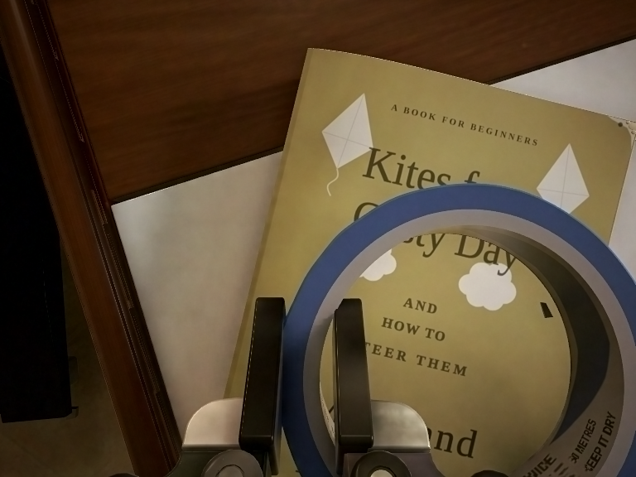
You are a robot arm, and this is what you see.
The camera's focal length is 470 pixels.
the spot at pixel (498, 238) depth estimate: 13.1 centimetres.
the spot at pixel (449, 174) observed depth: 18.7 centimetres.
the spot at pixel (310, 369) z distance from camera: 11.4 centimetres.
distance from the spot at pixel (500, 186) to the spot at pixel (622, 254): 14.6 centimetres.
camera range gap the spot at pixel (231, 298) over the spot at pixel (500, 186): 10.4 centimetres.
more remote of the spot at pixel (622, 254) and the spot at pixel (26, 456): The spot at pixel (26, 456).
